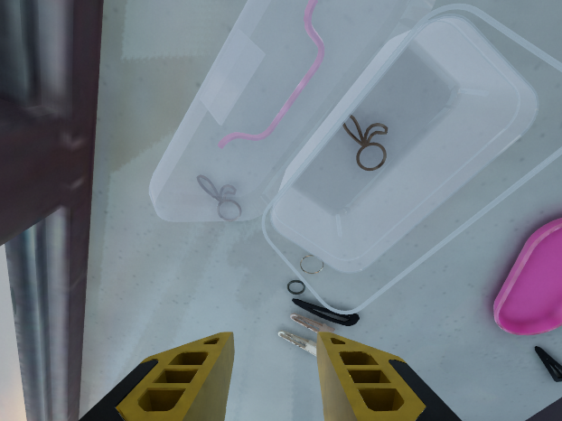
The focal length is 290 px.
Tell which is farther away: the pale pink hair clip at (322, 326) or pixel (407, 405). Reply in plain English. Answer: The pale pink hair clip at (322, 326) is farther.
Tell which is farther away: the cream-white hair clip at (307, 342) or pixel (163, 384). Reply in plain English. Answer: The cream-white hair clip at (307, 342) is farther.
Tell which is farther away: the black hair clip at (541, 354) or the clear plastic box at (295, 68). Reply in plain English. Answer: The black hair clip is farther.
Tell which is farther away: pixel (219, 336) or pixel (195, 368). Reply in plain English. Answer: Pixel (219, 336) is farther.
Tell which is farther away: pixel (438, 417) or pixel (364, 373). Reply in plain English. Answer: Pixel (364, 373) is farther.
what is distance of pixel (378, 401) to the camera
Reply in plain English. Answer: The depth is 8.5 centimeters.
